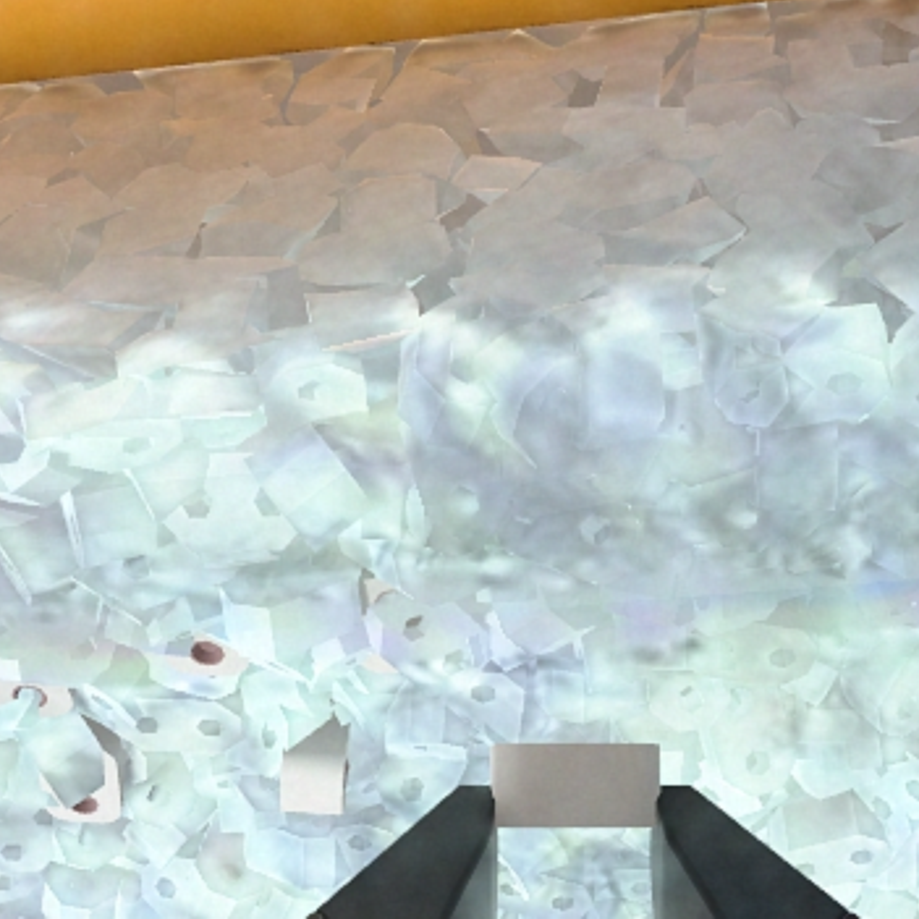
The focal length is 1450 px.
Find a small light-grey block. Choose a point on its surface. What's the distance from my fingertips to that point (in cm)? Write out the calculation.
Where the fingertips would meet: pixel (590, 813), depth ~ 15.0 cm
Small light-grey block: pixel (595, 778), depth ~ 14.2 cm
Ahead = object depth - fingertip depth = 14.2 - 15.0 = -0.8 cm
Right of the fingertips ~ 0.0 cm
Down from the fingertips ~ -0.6 cm
Distance = sqrt(ahead**2 + right**2 + down**2) = sqrt((-0.8)**2 + 0.0**2 + (-0.6)**2) = 1.0 cm
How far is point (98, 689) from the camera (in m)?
0.188
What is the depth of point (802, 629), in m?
0.181
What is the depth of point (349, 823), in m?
0.207
